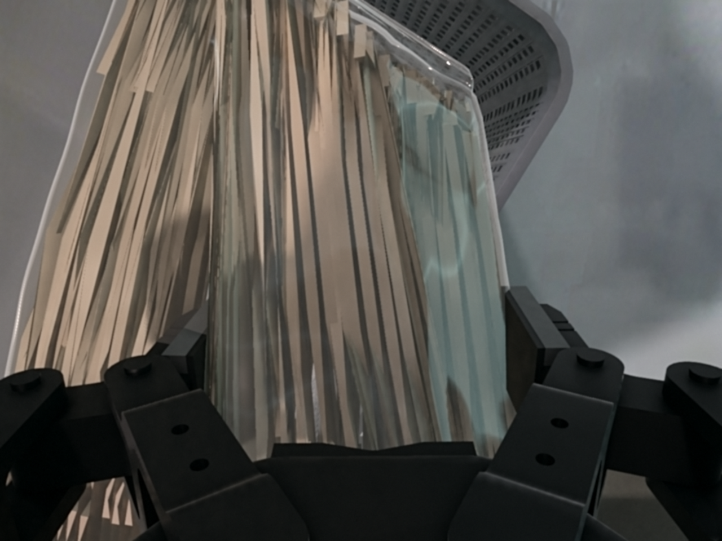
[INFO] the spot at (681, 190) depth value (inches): 13.0
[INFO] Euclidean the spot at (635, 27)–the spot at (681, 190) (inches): 3.7
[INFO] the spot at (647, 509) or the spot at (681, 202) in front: spot at (681, 202)
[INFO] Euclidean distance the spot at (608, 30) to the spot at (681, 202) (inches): 4.1
